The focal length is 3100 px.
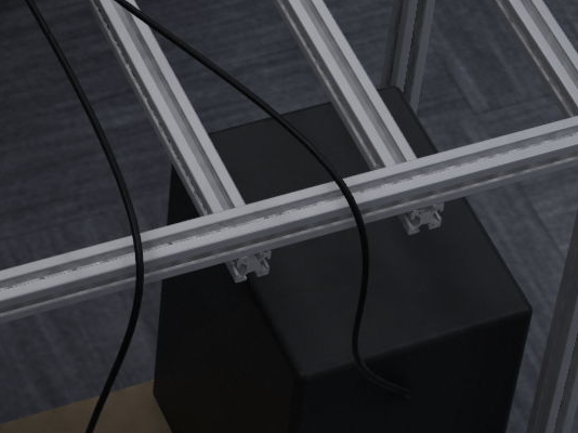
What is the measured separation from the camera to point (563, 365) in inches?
74.81

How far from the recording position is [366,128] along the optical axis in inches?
69.10

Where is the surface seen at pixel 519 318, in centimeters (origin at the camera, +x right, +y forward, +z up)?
(14.1, 189.8, -6.3)

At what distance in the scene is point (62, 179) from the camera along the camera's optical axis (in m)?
2.405

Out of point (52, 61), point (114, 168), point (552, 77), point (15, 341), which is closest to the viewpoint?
point (114, 168)

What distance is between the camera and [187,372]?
2.064 metres

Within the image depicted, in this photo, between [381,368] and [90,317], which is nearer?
[381,368]

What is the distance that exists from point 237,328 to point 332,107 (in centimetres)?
16.4

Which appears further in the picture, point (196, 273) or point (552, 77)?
point (196, 273)

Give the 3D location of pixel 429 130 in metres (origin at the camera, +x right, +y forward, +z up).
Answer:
(0.112, 2.471, 0.069)

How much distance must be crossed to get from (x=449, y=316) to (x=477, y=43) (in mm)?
684

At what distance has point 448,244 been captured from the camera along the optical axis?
1.928m

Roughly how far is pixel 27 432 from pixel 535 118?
0.567 metres

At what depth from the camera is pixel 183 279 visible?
201.9 cm

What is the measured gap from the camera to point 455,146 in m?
2.462

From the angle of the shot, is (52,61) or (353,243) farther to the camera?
(52,61)

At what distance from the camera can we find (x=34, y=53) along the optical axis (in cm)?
249.0

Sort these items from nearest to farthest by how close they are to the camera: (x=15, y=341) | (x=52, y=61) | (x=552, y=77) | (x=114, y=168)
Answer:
(x=114, y=168) < (x=552, y=77) < (x=15, y=341) < (x=52, y=61)

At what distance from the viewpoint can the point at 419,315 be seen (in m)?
1.888

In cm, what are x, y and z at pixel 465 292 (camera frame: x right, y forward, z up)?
(10.9, 190.3, -4.7)

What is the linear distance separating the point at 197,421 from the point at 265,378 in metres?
0.174

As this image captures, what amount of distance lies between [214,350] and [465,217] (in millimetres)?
187

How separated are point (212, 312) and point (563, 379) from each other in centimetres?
23.1
